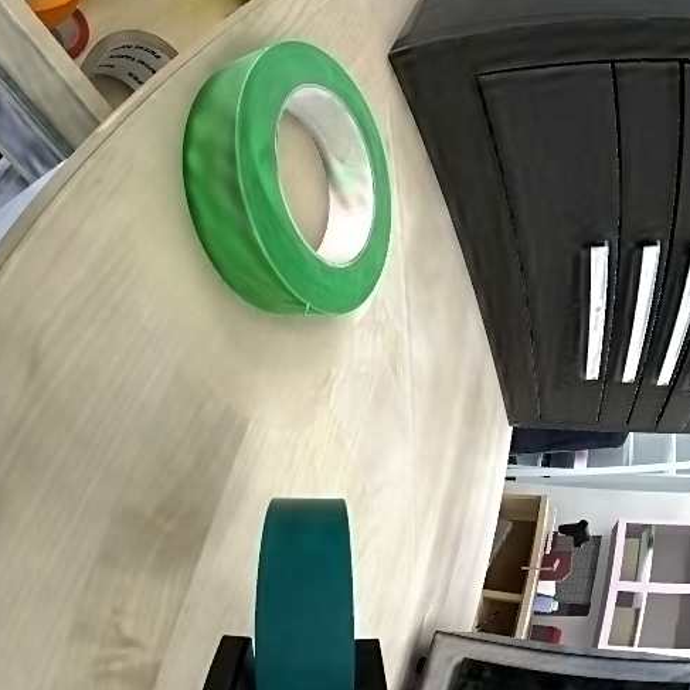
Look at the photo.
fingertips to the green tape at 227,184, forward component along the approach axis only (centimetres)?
4.3
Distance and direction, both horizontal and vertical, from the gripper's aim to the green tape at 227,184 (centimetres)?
2.6 to the left and 12.8 up
